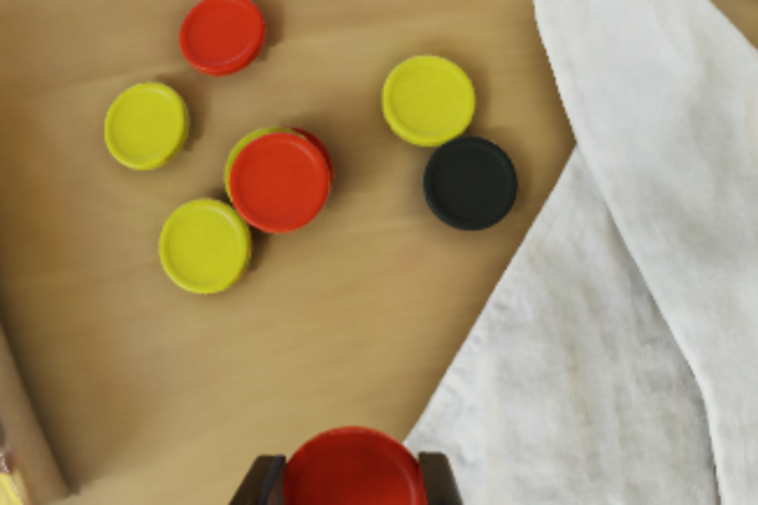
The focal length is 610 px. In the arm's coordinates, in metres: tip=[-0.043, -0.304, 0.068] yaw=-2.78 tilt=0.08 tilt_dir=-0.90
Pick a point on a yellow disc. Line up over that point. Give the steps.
Yellow disc: pixel (149, 143)
Spot straight below the gripper: (363, 428)
Error right in the picture ≈ -0.075 m
Error up in the picture ≈ 0.097 m
Picture right, in the arm's axes = (cos(yaw), sin(yaw)) = (cos(-2.78), sin(-2.78)) = (-0.935, -0.354)
Picture up, in the arm's axes = (-sin(yaw), cos(yaw)) = (0.354, -0.935)
Move = error right × picture right + error up × picture up = -0.075 × (-0.935, -0.354) + 0.097 × (0.354, -0.935) = (0.104, -0.064) m
Target = tip + move = (-0.043, -0.304) + (0.104, -0.064) = (0.061, -0.368) m
Length of the move = √(0.104² + (-0.064)²) = 0.122 m
Lined up to begin with (within 0.02 m)? 0.122 ≥ 0.02, so no
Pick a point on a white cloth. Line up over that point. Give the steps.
White cloth: pixel (698, 264)
Spot straight below the gripper: (363, 428)
Error right in the picture ≈ 0.109 m
Error up in the picture ≈ 0.053 m
Picture right, in the arm's axes = (cos(yaw), sin(yaw)) = (cos(-2.78), sin(-2.78)) = (-0.935, -0.354)
Picture up, in the arm's axes = (-sin(yaw), cos(yaw)) = (0.354, -0.935)
Move = error right × picture right + error up × picture up = 0.109 × (-0.935, -0.354) + 0.053 × (0.354, -0.935) = (-0.083, -0.088) m
Target = tip + move = (-0.043, -0.304) + (-0.083, -0.088) = (-0.126, -0.392) m
Length of the move = √((-0.083)² + (-0.088)²) = 0.121 m
Lined up to begin with (within 0.02 m)? 0.121 ≥ 0.02, so no
